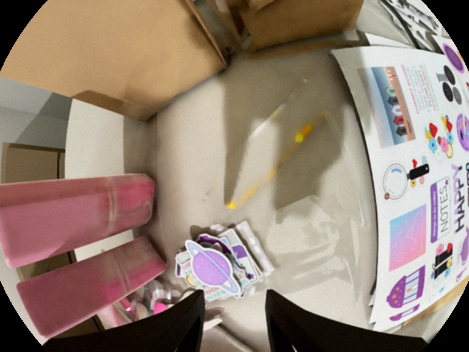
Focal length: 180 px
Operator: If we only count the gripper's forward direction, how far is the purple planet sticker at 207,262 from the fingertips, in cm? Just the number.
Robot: 3.7
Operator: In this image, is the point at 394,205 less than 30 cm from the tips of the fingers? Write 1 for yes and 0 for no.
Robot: 1
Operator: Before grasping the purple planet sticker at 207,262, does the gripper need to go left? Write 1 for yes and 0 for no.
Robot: 1
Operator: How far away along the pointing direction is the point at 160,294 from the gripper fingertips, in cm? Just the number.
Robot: 5.2
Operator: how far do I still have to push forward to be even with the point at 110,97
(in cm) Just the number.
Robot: 1.6
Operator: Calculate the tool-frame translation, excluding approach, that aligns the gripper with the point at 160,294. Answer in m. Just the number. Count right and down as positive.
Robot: (-0.068, 0.047)
